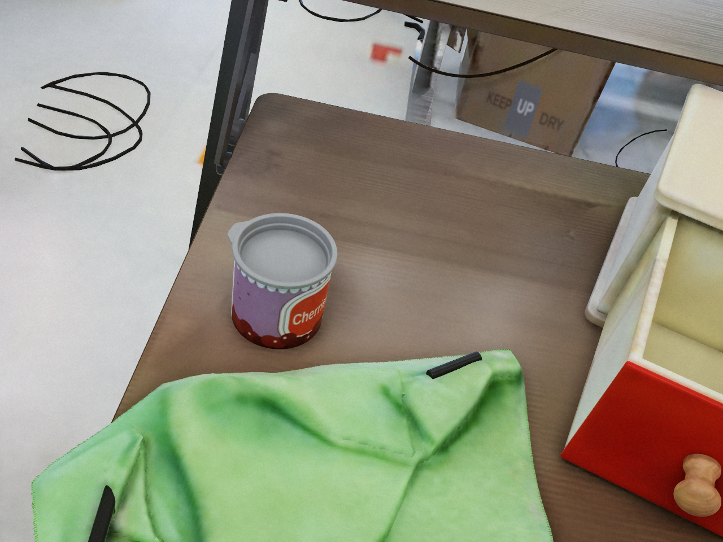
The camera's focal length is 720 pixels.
Operator: Which is farther away in this picture, the surface at (512, 531) or the surface at (84, 74)?
Robot: the surface at (84, 74)
Operator: whether the surface at (250, 143) is farther from the viewer than the surface at (491, 367)
Answer yes or no.
Robot: yes
Operator: How far into the scene is the can at pixel (265, 280), counting from the camera?
Robot: roughly 38.0 cm
Operator: What's the depth to the surface at (179, 435)?
Robot: roughly 34.3 cm
Operator: At what distance from the camera does the surface at (497, 419) appear?
Robot: roughly 40.5 cm
